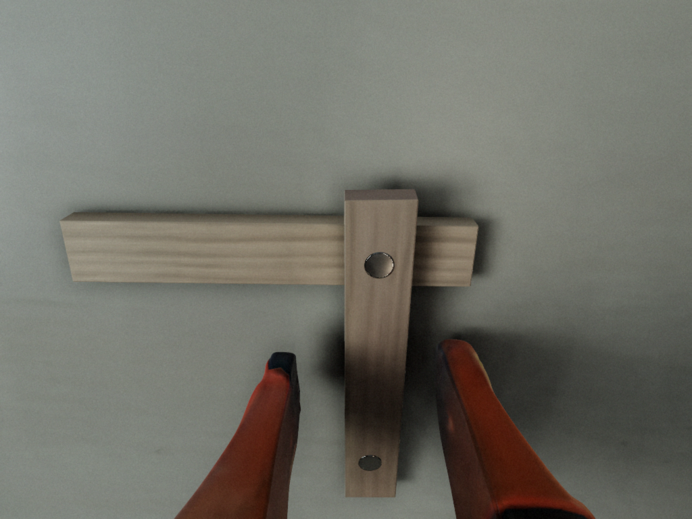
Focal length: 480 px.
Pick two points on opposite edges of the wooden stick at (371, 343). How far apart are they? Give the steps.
Actual span ≈ 1.7 cm
Endpoints: (344, 343), (407, 343)
Apparent span = 407 − 344 = 63 px
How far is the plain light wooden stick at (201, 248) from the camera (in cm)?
13.2
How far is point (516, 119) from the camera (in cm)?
12.1
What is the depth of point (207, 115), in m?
0.12
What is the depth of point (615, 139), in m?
0.12
